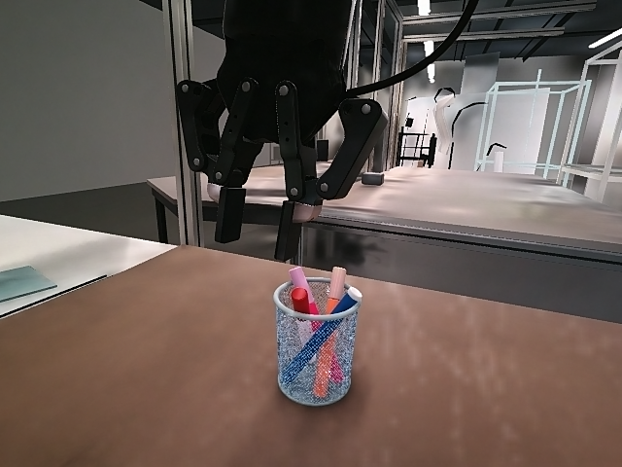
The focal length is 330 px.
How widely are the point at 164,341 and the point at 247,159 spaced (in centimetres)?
32.0

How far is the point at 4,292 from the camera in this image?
547 mm

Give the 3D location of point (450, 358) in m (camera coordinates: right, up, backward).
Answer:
(0.174, -0.156, -0.419)

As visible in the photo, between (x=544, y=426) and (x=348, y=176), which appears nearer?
(x=348, y=176)

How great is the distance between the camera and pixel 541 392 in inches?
14.43

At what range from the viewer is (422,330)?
479mm

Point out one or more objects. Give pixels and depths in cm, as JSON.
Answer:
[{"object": "mesh pen cup", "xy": [302, 394], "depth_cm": 35.1}, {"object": "pale teal rectangular sheet", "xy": [22, 285], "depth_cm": 57.2}]

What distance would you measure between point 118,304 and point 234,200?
1.351 ft

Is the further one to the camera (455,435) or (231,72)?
(455,435)

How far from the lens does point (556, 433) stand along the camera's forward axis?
31.5 cm

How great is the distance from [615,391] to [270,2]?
1.654 ft

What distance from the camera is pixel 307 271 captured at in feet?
2.211

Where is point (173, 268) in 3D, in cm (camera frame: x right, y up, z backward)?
(-27.7, -6.9, -67.2)

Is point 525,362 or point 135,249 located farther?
point 135,249

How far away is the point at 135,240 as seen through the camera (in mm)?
839

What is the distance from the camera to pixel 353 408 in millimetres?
337

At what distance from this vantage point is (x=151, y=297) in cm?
55.1

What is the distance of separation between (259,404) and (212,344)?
12.3 cm
